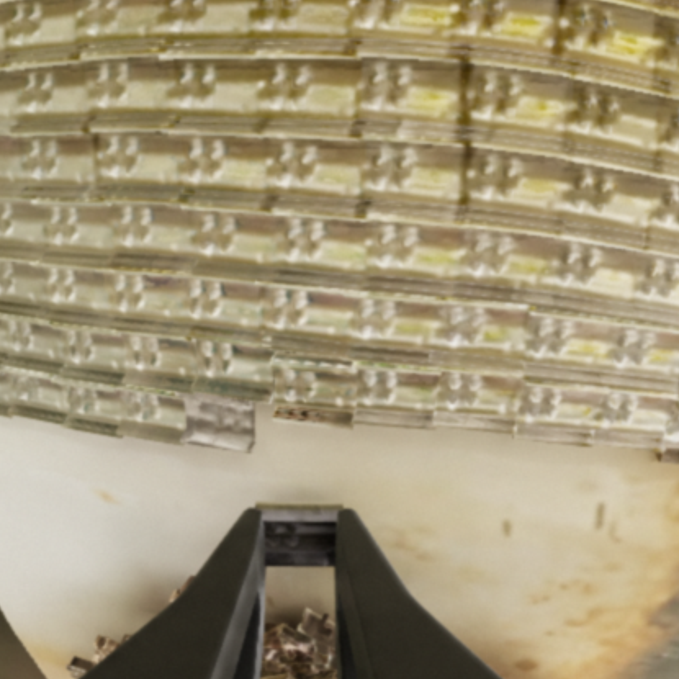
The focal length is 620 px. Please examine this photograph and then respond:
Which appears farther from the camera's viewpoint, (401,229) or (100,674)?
(401,229)

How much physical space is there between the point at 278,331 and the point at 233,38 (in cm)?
5.2

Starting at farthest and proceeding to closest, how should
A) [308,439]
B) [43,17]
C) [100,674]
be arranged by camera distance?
1. [308,439]
2. [43,17]
3. [100,674]

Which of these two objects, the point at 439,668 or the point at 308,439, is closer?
the point at 439,668

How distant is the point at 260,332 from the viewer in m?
0.113

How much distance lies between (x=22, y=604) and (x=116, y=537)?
2.61 inches

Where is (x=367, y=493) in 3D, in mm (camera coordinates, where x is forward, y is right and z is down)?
(128, 6, 32)

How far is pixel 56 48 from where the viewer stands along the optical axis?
0.093m

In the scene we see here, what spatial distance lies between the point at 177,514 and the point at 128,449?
2.1 cm

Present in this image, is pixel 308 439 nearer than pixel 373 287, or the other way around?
pixel 373 287

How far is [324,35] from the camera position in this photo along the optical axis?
8.8cm

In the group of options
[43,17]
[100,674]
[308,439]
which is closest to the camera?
[100,674]

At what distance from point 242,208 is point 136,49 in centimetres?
3.2

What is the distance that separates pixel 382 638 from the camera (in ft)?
0.207

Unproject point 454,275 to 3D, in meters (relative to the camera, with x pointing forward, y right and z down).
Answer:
(0.102, 0.019, -0.011)

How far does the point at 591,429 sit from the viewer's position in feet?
0.364

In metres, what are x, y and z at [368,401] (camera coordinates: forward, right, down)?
(0.114, 0.005, 0.011)

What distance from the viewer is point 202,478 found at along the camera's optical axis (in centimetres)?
13.3

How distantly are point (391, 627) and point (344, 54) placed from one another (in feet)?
0.256

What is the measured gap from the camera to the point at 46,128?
3.83 inches

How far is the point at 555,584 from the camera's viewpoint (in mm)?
133

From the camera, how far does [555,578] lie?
0.432ft

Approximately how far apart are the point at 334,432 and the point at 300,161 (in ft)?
0.176
